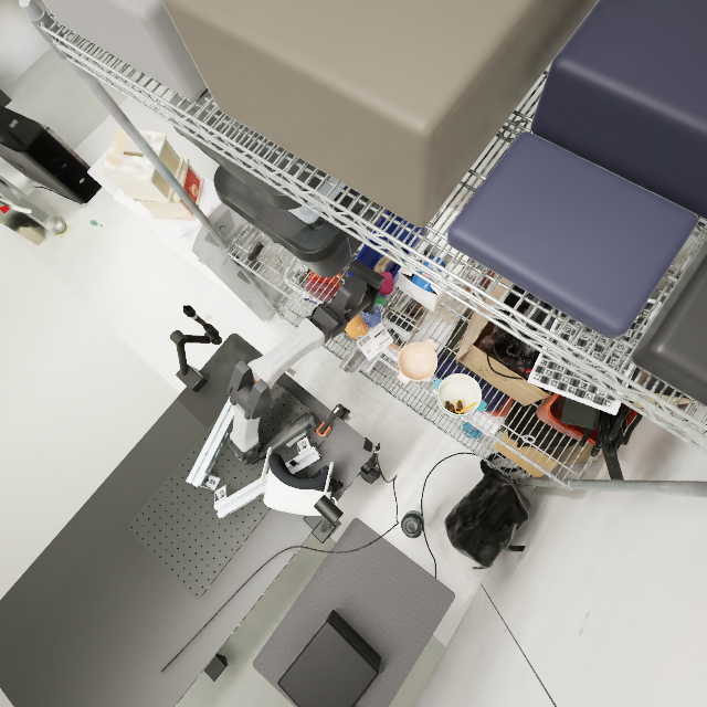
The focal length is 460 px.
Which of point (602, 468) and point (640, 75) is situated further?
point (602, 468)

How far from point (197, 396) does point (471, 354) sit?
0.850 metres

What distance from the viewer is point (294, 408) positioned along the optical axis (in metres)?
1.397

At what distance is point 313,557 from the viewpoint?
202.4cm

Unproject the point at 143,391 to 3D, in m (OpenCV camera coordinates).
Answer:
(-1.058, 0.192, 2.321)

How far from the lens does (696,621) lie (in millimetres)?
698

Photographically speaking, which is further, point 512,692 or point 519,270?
point 512,692

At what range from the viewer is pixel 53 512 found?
2220mm

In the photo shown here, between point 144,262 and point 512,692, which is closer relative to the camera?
point 512,692

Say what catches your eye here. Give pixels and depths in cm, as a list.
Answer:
- blue rectangular box (556, 234): 55.0 cm

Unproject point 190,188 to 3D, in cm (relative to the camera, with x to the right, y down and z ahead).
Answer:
(-53.8, -54.6, 152.5)

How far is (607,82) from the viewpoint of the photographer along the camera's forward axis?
0.506 metres

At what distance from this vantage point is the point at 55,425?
233.2cm

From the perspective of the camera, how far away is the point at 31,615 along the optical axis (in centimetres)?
135.5

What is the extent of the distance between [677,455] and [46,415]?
8.662ft

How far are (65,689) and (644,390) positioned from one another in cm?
164.0

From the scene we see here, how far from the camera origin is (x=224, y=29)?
0.506 metres

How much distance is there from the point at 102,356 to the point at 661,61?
2530 mm
